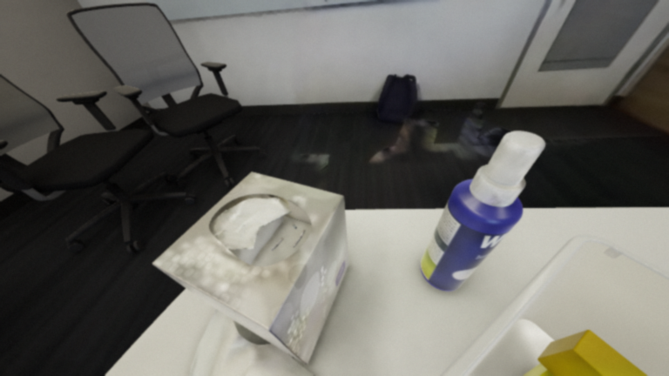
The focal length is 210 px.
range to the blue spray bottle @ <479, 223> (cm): 16.0
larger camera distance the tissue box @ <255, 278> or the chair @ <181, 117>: chair
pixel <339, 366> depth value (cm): 20.6
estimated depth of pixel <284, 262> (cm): 14.7
